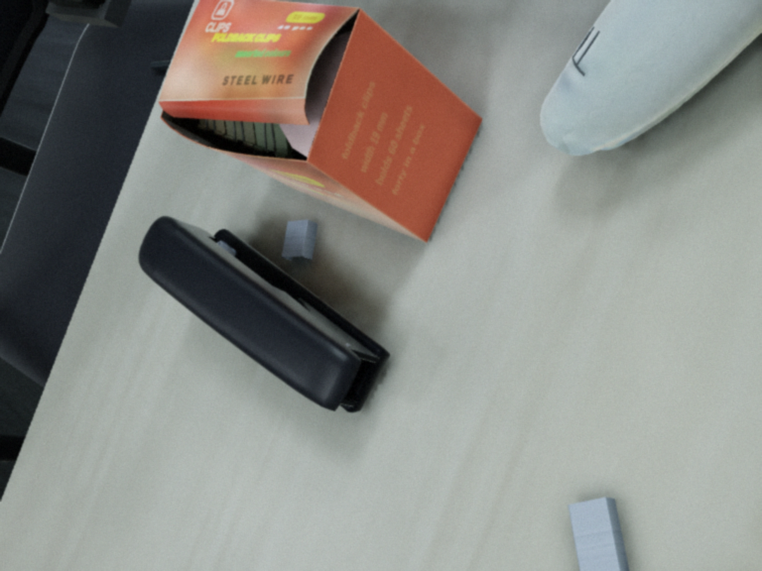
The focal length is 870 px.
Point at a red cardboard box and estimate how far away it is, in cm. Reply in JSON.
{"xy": [268, 66], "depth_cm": 28.2}
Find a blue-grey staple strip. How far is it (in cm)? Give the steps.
Position in the image: (297, 234)
Opposite edges: (297, 256), (303, 220)
Apparent size = sqrt((303 - 297)^2 + (256 - 220)^2) = 36 px
Actual size ≈ 1.6 cm
Depth = focal length * actual size / apparent size = 870 * 1.6 / 36 = 38.7 cm
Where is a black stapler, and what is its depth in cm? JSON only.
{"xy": [255, 292], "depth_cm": 32.6}
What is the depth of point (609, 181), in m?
0.290
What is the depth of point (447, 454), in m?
0.304
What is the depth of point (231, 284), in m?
0.333
